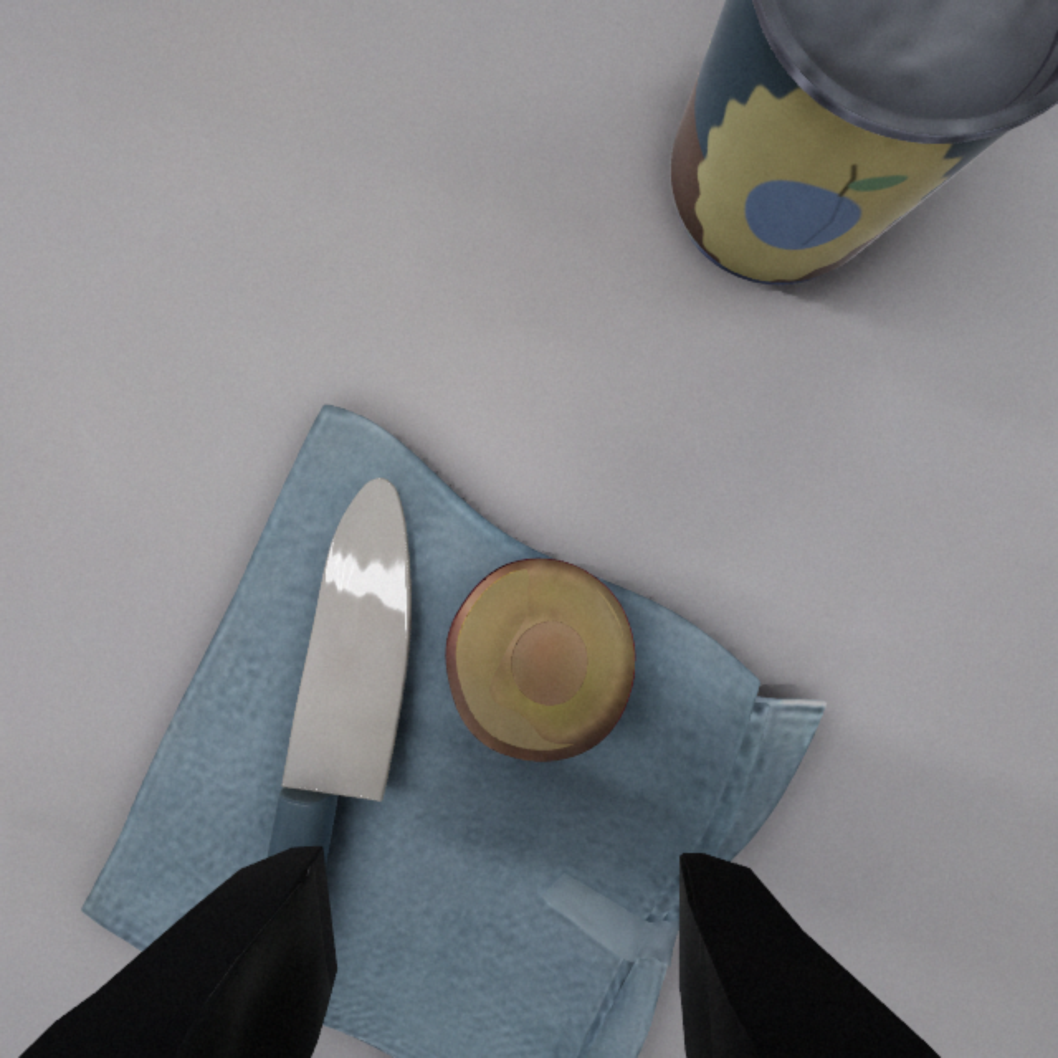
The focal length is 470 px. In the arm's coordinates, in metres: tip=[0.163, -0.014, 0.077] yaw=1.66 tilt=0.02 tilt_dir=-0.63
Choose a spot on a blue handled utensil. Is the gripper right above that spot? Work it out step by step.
Blue handled utensil: pixel (334, 698)
Going straight down, the gripper lands at: (516, 753)
Gap right in the image ≈ -0.047 m
Gap up in the image ≈ 0.017 m
Image right, in the arm's axes = (cos(yaw), sin(yaw)) = (cos(1.66), sin(1.66)) = (-0.089, 0.996)
Image up, in the arm's axes = (-sin(yaw), cos(yaw)) = (-0.996, -0.089)
Move = gap right · image right + gap up · image up = -0.047 · (-0.089, 0.996) + 0.017 · (-0.996, -0.089) = (-0.013, -0.048) m
New position = tip + move = (0.163, -0.014) + (-0.013, -0.048) = (0.150, -0.062) m
Length of the move = √((-0.013)² + (-0.048)²) = 0.050 m
Lined up (within 0.02 m)? 0.050 ≥ 0.02, so no
